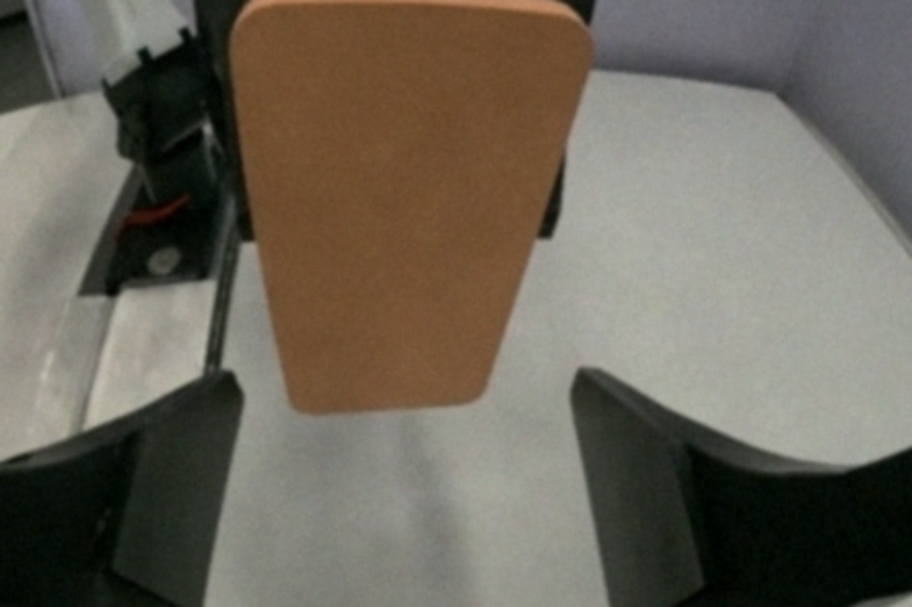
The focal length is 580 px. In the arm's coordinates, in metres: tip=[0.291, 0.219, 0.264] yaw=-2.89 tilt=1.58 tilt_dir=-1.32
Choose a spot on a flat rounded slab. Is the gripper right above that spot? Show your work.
Flat rounded slab: pixel (472, 97)
Spot straight below the gripper: (413, 575)
Error right in the picture ≈ 0.015 m
Error up in the picture ≈ 0.030 m
Picture right, in the arm's axes = (cos(yaw), sin(yaw)) = (cos(-2.89), sin(-2.89)) = (-0.969, -0.249)
Picture up, in the arm's axes = (-sin(yaw), cos(yaw)) = (0.249, -0.969)
Move = error right · picture right + error up · picture up = 0.015 · (-0.969, -0.249) + 0.030 · (0.249, -0.969) = (-0.007, -0.033) m
Target = tip + move = (0.291, 0.219) + (-0.007, -0.033) = (0.284, 0.186) m
Length of the move = √((-0.007)² + (-0.033)²) = 0.034 m
Lined up (within 0.02 m)? 0.034 ≥ 0.02, so no
